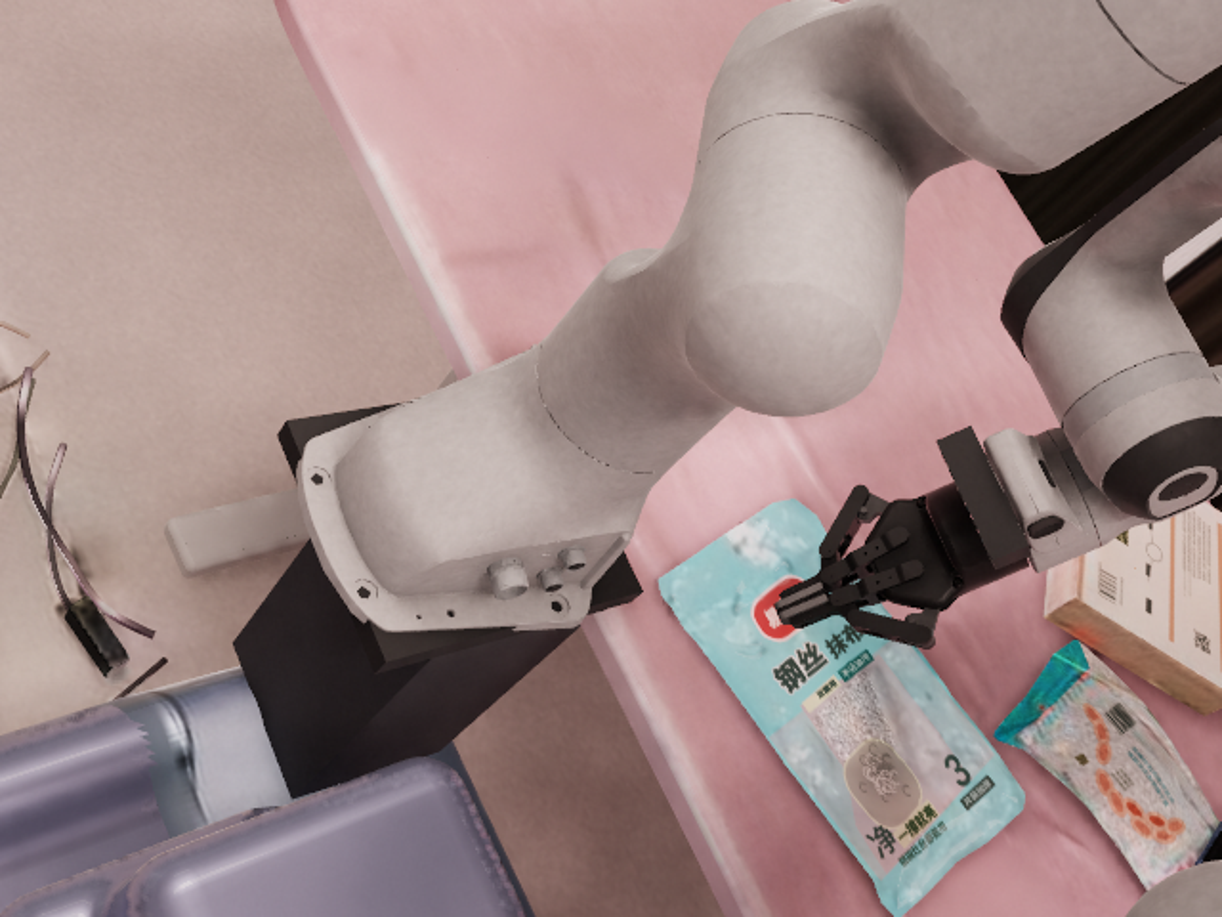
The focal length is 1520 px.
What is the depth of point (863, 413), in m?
1.270
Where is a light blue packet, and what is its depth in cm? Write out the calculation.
Location: (812, 684)
Opposite edges: (727, 533), (962, 858)
Size in the image = sqrt((962 - 727)^2 + (858 - 533)^2) = 401 px
Actual size: about 28.2 cm
Distance = focal length * actual size / size in the image = 1520 * 28.2 / 401 = 106.9 cm
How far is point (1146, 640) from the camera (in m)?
1.238
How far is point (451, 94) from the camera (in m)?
1.218
